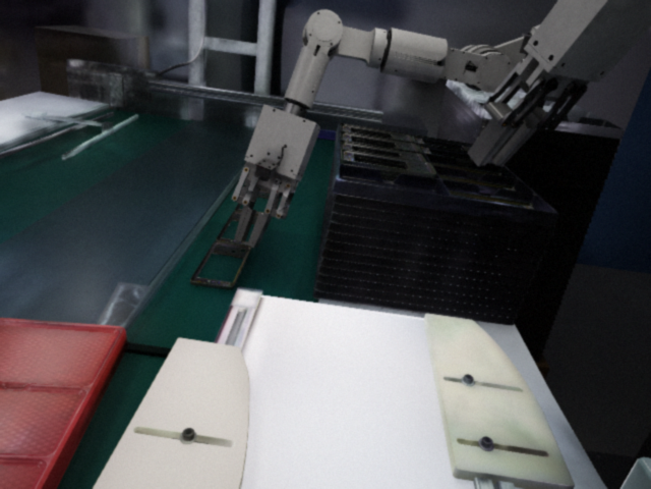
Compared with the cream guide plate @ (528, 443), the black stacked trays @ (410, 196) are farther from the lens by 314 mm.
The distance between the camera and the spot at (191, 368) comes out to 473 mm.
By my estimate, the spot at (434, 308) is 841 mm from the camera.
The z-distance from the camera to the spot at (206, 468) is 376 mm.
